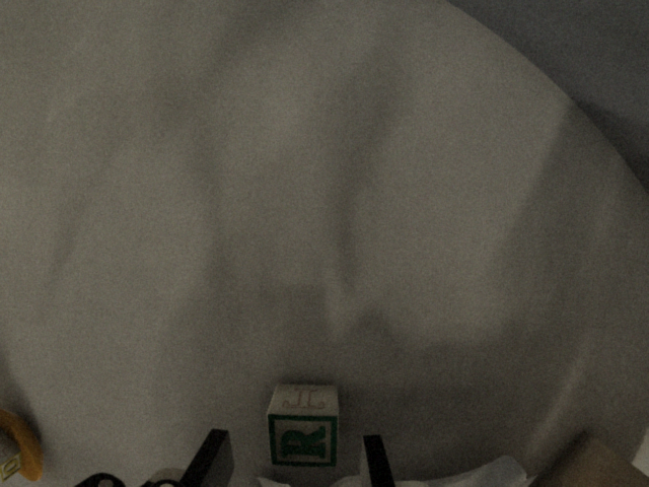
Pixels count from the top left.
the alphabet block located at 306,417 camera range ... 11.6 centimetres
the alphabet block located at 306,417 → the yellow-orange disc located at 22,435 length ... 24.5 centimetres
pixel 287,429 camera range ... 11.7 centimetres
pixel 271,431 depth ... 11.6 centimetres
